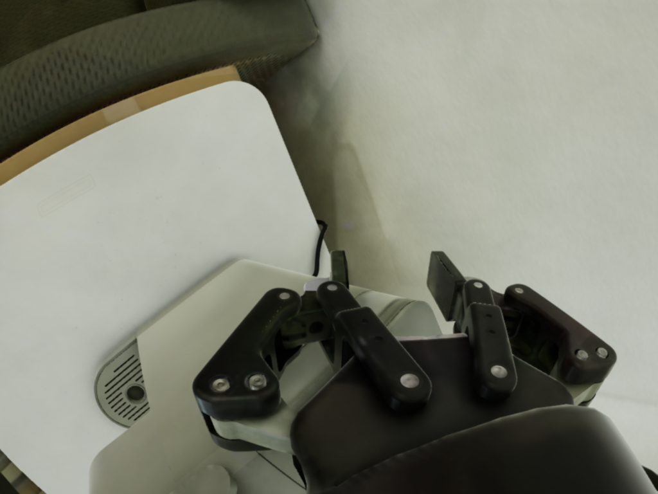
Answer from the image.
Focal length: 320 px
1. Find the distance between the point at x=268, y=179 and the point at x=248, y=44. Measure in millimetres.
248 millimetres
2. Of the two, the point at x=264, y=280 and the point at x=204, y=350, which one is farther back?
The point at x=264, y=280
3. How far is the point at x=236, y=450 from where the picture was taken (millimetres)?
79 millimetres
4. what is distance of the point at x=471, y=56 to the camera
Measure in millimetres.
354 millimetres
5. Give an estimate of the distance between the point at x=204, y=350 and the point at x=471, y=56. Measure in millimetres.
465 millimetres
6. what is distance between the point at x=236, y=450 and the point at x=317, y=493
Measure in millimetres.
42 millimetres
